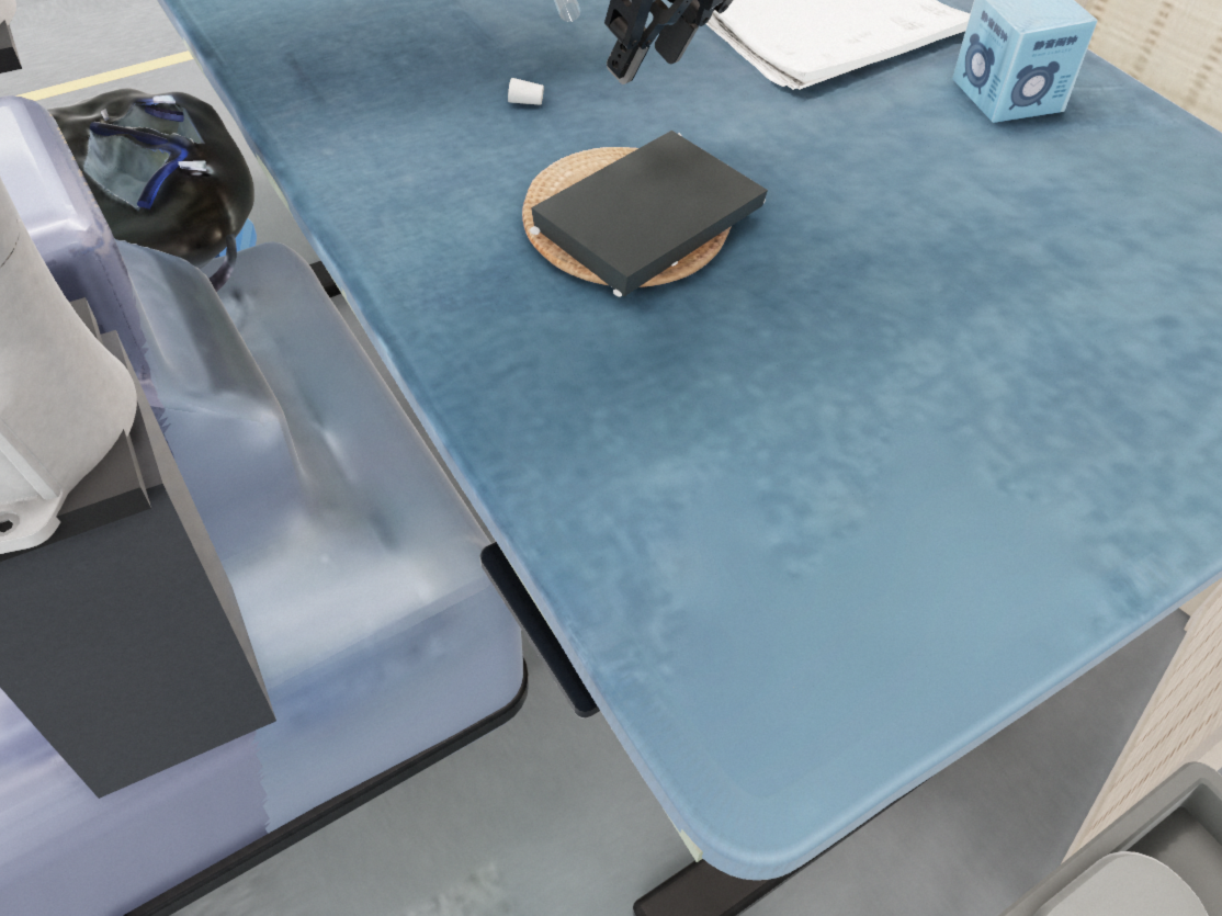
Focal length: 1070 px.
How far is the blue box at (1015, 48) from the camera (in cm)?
87.5
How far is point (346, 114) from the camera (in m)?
0.879
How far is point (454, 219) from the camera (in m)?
0.799
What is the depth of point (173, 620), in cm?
72.9
